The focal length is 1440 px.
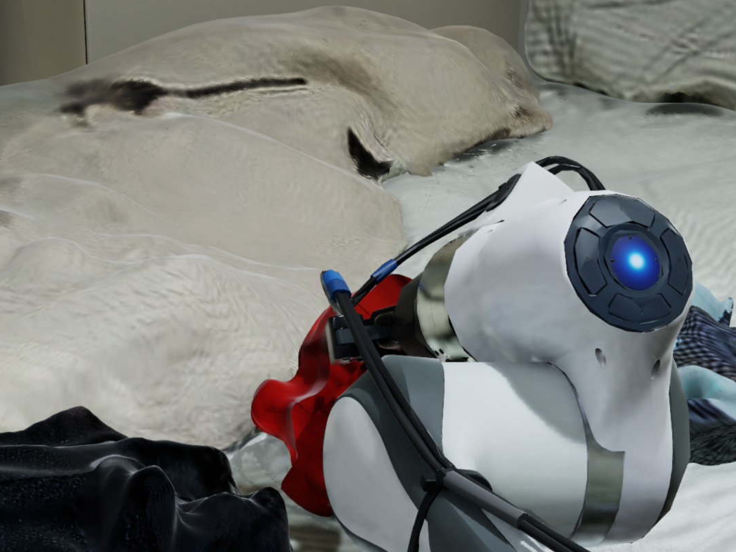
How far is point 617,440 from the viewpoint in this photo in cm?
69.5

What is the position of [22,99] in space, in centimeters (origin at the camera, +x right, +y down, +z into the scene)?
(-43.9, -22.5, 182.2)

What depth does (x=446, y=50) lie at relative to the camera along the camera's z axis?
6.814 feet

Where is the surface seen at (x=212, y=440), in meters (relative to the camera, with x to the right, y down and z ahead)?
(-0.122, 0.129, 1.126)

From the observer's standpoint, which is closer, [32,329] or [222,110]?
[32,329]

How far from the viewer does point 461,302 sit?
77.5 centimetres

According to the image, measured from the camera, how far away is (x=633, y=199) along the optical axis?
70.3 centimetres

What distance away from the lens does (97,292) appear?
1148 mm

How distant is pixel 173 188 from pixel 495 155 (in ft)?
1.897

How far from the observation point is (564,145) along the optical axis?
210.0 centimetres

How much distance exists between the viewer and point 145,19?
2480mm

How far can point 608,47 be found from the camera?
2387 millimetres

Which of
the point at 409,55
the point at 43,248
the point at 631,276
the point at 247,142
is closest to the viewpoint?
the point at 631,276

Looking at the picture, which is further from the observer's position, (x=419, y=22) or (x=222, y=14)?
(x=419, y=22)

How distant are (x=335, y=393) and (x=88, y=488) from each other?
0.212 meters

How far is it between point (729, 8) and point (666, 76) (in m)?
0.146

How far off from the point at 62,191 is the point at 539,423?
898 millimetres

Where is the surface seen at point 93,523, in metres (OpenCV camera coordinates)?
(-0.168, 0.151, 0.880)

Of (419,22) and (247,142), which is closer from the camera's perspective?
(247,142)

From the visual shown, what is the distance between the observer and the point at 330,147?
1.821m

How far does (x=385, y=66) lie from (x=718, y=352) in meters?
0.934

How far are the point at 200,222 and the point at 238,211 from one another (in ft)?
0.193

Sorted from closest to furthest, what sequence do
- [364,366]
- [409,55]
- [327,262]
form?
[364,366], [327,262], [409,55]
